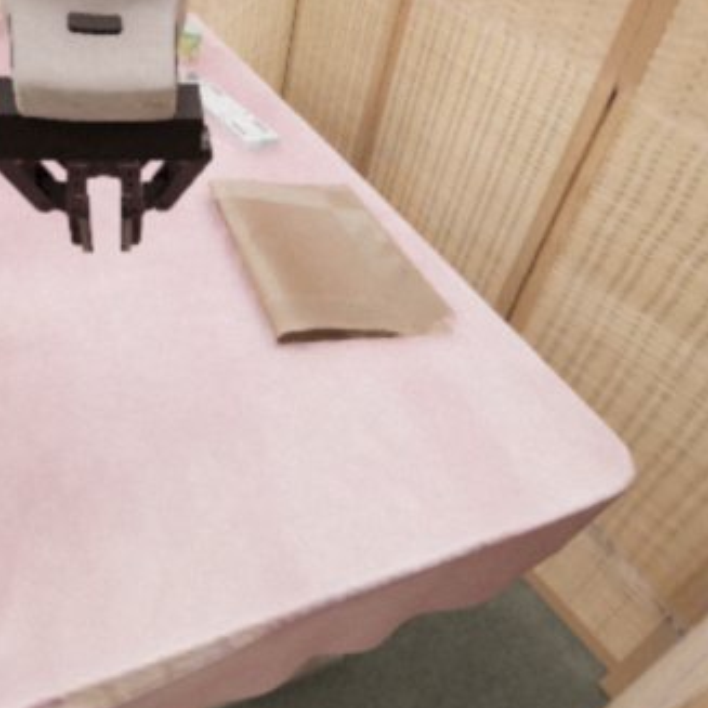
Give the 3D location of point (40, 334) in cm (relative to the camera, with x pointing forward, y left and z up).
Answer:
(60.3, 31.2, 2.2)

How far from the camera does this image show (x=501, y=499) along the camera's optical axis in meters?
0.604

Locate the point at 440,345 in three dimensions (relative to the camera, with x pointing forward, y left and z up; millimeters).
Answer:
(738, -87, 16)

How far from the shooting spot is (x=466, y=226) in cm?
125.4

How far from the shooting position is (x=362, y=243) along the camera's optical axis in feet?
2.771

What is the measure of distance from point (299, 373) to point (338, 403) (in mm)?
51

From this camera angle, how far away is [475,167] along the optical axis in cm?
120.2

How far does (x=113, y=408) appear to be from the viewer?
56.4 cm

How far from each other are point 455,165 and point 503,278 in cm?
23.2

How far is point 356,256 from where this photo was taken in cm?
81.6

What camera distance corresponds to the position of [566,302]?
3.691ft

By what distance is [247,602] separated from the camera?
476mm

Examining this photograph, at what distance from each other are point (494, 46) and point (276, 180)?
0.474 meters

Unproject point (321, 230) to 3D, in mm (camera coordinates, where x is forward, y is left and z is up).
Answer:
(837, 49, 166)

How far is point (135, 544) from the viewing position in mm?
482
